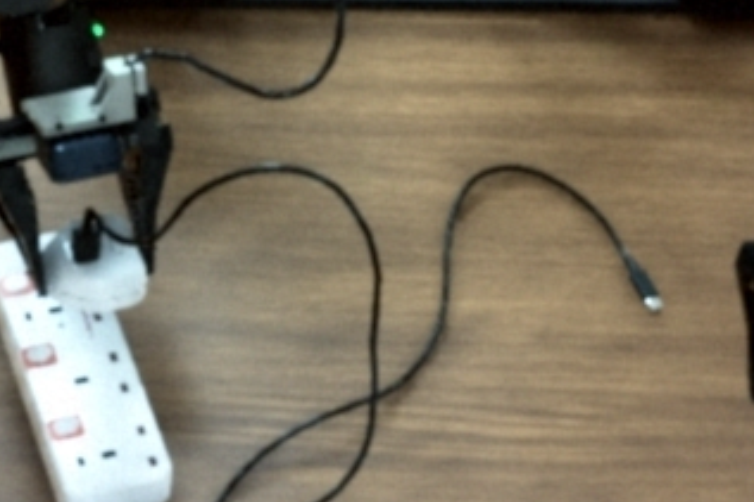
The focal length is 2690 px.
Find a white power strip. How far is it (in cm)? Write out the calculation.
Pixel: (91, 429)
Endpoints: (21, 393), (130, 357)
Apparent size = √((130 - 21)² + (393 - 357)²) = 115 px
Real size ≈ 6.6 cm
Depth = focal length × real size / apparent size = 2690 × 6.6 / 115 = 154.4 cm
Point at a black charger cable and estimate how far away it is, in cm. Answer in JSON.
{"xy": [253, 170], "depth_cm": 137.5}
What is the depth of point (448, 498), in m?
1.535
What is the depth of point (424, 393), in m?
1.583
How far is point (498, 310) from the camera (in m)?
1.629
